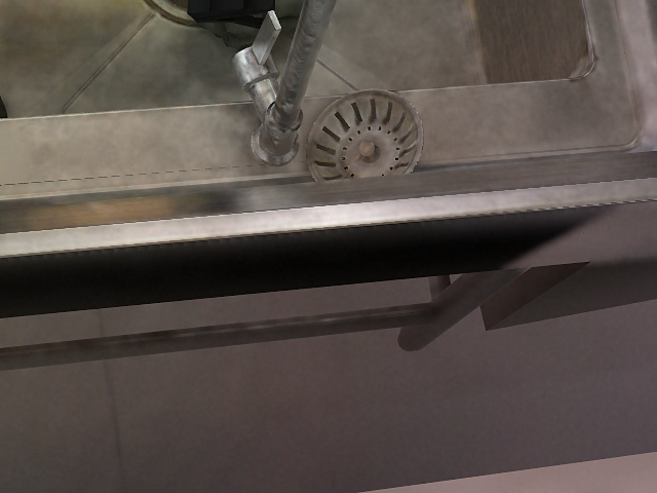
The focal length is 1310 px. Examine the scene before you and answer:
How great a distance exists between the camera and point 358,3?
3.837 feet

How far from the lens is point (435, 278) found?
4.918 ft

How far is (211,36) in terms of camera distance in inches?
44.76

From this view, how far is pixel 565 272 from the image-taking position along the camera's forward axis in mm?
1321

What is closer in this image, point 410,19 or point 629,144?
point 629,144

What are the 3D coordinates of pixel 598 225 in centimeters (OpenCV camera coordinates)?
(17.1, -1.3, 82.7)

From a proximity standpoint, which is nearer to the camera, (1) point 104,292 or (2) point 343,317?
(1) point 104,292

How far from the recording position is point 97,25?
1.119 meters

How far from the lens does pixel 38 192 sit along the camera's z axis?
851 millimetres

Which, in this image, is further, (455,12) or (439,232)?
(455,12)

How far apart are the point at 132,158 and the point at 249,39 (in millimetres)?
278

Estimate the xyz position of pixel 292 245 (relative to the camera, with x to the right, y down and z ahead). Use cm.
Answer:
(-2.1, 0.0, 76.6)

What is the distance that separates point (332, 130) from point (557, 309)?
2.323 feet

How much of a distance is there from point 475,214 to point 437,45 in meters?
0.440

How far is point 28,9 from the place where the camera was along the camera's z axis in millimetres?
1108

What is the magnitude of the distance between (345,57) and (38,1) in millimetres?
268

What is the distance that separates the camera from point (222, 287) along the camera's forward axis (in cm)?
84.4
